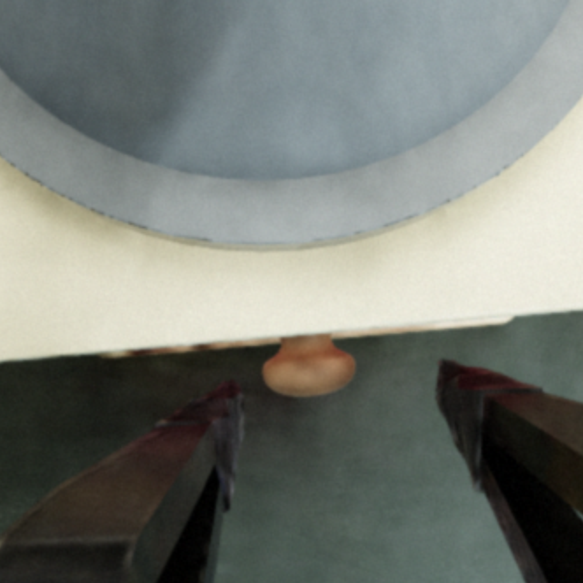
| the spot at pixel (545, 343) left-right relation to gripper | Right |
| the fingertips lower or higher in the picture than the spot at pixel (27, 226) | Lower |
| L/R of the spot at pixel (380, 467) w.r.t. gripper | Right |
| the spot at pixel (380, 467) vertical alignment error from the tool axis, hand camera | Down: 0.061 meters |
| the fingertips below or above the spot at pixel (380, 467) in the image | Above |
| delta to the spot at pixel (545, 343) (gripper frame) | Right: 0.084 meters, down: 0.024 meters, forward: 0.053 meters |
